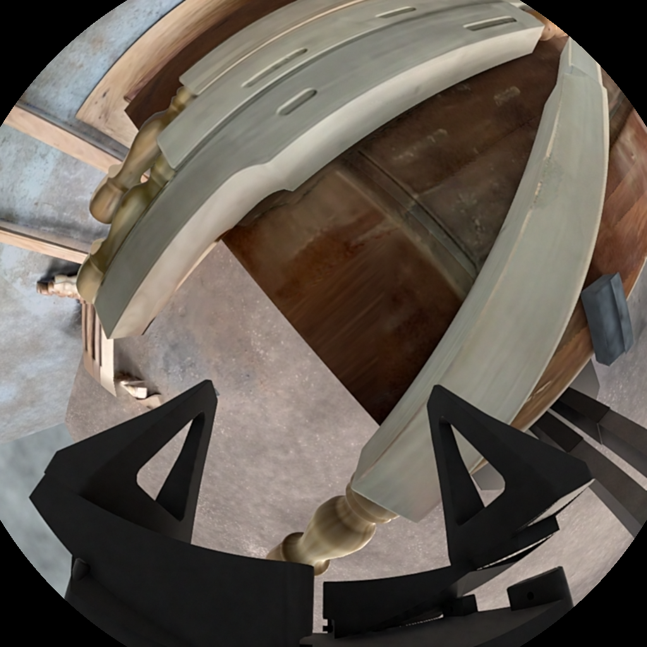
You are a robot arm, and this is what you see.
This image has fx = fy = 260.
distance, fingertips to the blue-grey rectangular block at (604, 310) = 277 millimetres.
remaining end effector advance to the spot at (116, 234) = 155 millimetres.
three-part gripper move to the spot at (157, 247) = Left 147 millimetres, then up 47 millimetres, then forward 116 millimetres.
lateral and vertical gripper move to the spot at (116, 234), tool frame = Left 233 millimetres, then up 64 millimetres.
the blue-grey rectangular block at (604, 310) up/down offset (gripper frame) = Up 22 millimetres.
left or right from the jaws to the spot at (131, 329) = Left.
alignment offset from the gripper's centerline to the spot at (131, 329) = Left 217 millimetres, then down 41 millimetres.
